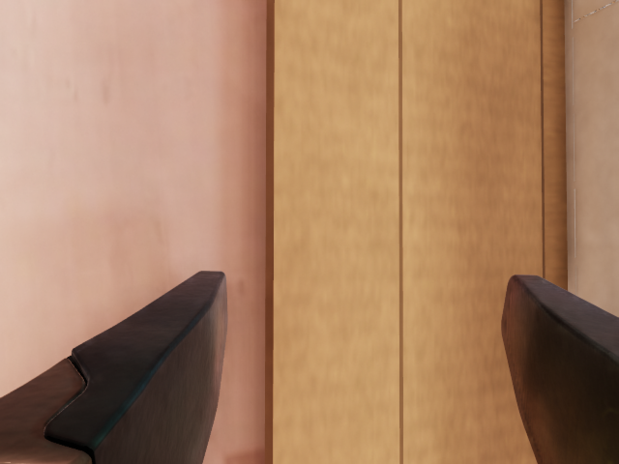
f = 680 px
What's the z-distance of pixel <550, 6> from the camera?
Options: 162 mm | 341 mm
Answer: 162 mm
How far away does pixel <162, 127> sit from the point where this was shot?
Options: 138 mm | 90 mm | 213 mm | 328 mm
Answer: 138 mm
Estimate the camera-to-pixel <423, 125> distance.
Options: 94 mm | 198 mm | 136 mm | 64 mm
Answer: 136 mm
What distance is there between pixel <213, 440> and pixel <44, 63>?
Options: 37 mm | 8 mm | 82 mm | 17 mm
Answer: 82 mm
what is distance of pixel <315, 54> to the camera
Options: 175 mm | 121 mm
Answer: 121 mm
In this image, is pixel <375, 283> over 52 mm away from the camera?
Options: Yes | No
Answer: Yes
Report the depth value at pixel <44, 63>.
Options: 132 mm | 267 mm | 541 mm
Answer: 132 mm
